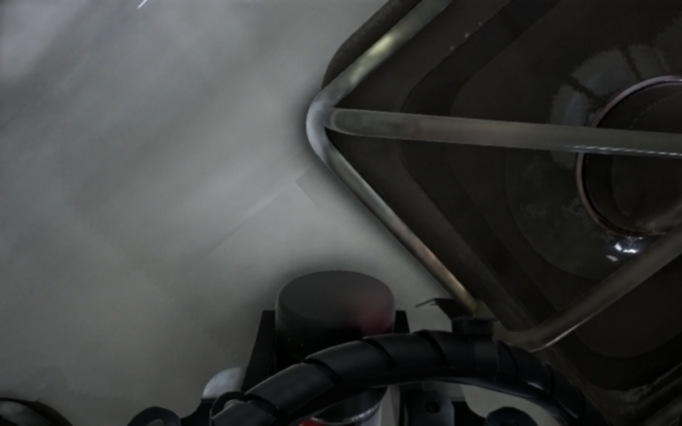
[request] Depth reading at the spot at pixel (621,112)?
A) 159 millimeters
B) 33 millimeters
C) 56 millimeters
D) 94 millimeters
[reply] A)
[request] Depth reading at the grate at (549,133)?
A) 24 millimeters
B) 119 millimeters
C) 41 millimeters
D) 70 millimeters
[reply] B)
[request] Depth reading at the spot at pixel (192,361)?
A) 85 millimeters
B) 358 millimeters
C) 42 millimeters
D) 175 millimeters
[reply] D)
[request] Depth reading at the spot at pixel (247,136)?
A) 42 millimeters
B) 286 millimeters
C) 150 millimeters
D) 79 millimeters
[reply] C)
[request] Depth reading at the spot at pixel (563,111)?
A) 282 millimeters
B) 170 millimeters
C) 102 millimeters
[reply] B)
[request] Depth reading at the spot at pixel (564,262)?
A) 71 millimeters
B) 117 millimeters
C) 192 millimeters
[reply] C)
